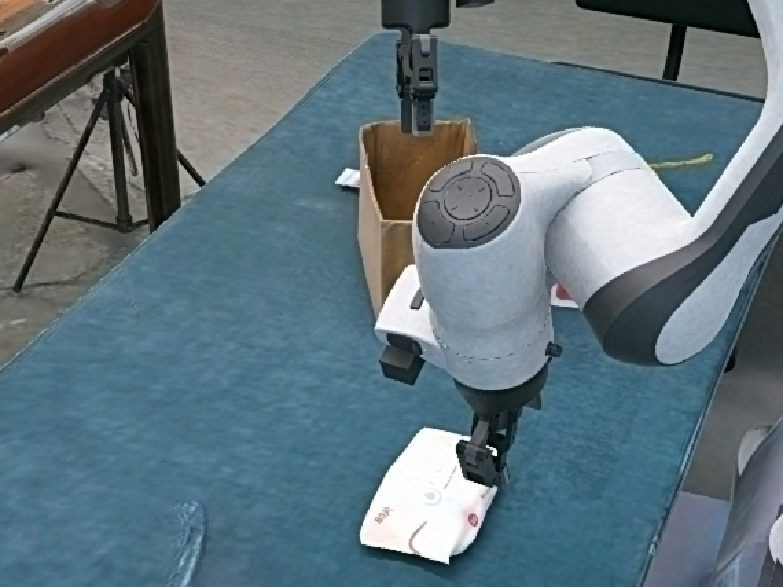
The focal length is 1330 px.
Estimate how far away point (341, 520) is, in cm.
126.3
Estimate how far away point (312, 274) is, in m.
1.605
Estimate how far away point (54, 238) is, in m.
3.082
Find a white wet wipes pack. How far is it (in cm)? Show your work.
Position in the image: (425, 498)
Opposite edges: (384, 476), (483, 520)
Span in pixels = sqrt((483 - 384)**2 + (520 - 476)**2) = 108 px
Real span ~ 10.5 cm
Depth = focal length * real span / span in pixels = 1330 * 10.5 / 108 = 129.3 cm
